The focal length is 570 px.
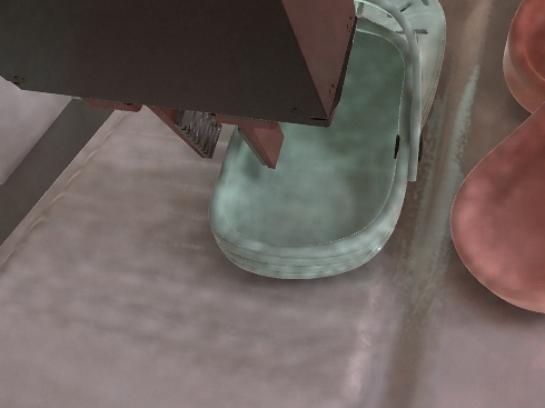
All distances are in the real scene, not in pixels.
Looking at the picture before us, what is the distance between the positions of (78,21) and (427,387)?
183mm

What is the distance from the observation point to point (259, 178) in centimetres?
30.1

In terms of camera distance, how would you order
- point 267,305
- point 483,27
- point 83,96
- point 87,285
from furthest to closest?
point 483,27, point 87,285, point 267,305, point 83,96

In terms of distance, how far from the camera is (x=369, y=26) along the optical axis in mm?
290

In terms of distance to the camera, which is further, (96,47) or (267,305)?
(267,305)

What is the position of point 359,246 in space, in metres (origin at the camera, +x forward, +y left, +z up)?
(0.244, -0.038, -0.018)

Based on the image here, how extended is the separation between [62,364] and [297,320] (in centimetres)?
11.0

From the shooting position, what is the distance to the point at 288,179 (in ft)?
0.99

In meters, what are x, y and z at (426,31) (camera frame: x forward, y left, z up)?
(0.336, -0.092, 0.103)

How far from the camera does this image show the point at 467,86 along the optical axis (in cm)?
34.5

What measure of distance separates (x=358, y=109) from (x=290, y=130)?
4.6 cm

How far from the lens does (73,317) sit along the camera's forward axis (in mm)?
276

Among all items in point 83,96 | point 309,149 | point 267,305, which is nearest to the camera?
point 83,96

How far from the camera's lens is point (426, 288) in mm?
258

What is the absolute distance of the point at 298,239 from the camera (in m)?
0.27

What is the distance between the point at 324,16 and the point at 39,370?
20.3 cm

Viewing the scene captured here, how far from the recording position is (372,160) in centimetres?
30.0

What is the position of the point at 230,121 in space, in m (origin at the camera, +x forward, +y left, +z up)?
(0.221, 0.016, 0.032)

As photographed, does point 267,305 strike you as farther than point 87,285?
No

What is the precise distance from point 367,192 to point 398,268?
0.132 ft

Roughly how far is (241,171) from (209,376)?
0.344 feet

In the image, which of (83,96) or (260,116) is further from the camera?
(83,96)

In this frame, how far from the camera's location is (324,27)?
0.17 m
